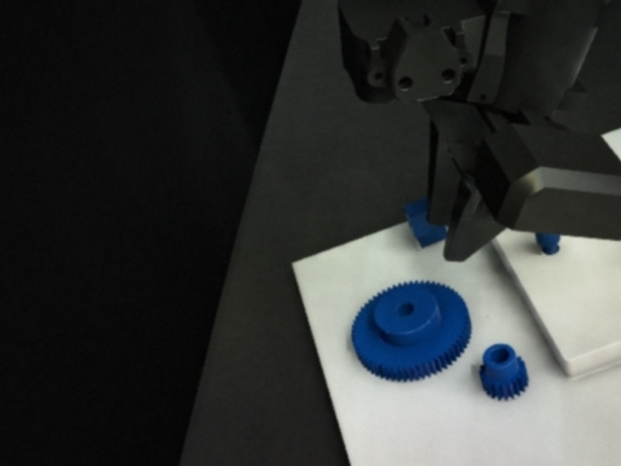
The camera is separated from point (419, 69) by 40.6 centimetres.
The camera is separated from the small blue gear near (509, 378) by 47.6 centimetres.
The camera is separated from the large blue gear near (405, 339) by 50.7 centimetres.
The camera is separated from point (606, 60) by 67.3 centimetres.
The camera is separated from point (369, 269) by 57.7 centimetres.
